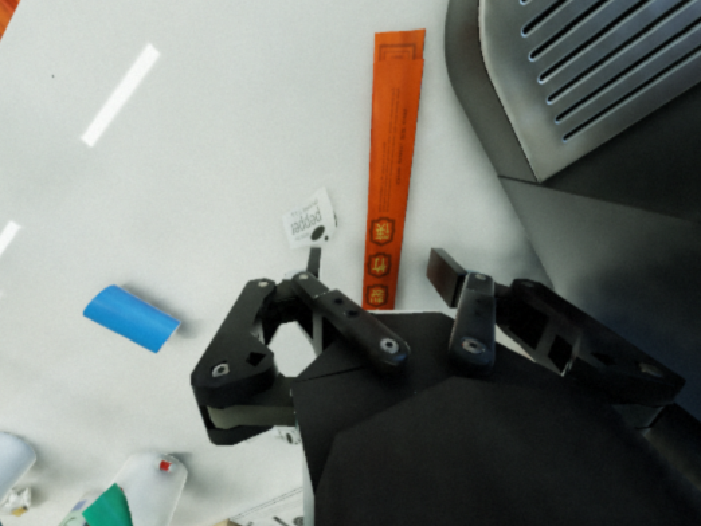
> depth from camera for the blue cylinder @ x=110, y=306
Reply in plain English.
Its depth is about 17.5 cm.
> Where along the depth axis is the drip tray grate @ x=505, y=20, counting from the camera? Reply in plain English.
10.9 cm, roughly.
> When you look at this photo, can you tell me which of the two, pixel x=108, y=142 or pixel x=63, y=338, is positioned farther away from the camera that took it? Reply in plain English.
Farther: pixel x=63, y=338
> distance from camera to the green cylinder @ x=114, y=514? Reply in plain English.
The green cylinder @ x=114, y=514 sits about 24.0 cm away.
> So how far away from us is pixel x=3, y=353 in this picture? Reply in plain English.
Depth: 21.8 cm.
> Distance from the green cylinder @ x=114, y=514 to the blue cylinder @ x=110, y=306? Reply in plain English.
23.6 cm
